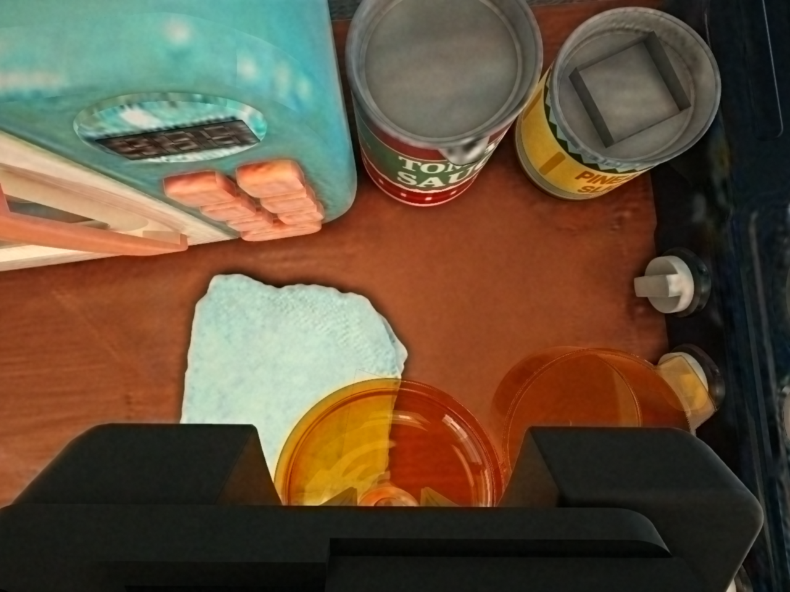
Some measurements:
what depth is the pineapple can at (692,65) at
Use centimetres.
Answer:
From the lens, the pineapple can at (692,65) is about 18.0 cm away.
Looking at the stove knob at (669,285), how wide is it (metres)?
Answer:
Measured across, the stove knob at (669,285) comes to 0.029 m.
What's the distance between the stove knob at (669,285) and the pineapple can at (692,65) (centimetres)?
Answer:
The estimated distance from the pineapple can at (692,65) to the stove knob at (669,285) is 9.5 cm.
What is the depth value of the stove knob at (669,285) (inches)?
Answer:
In camera coordinates, the stove knob at (669,285) has a depth of 7.9 in.
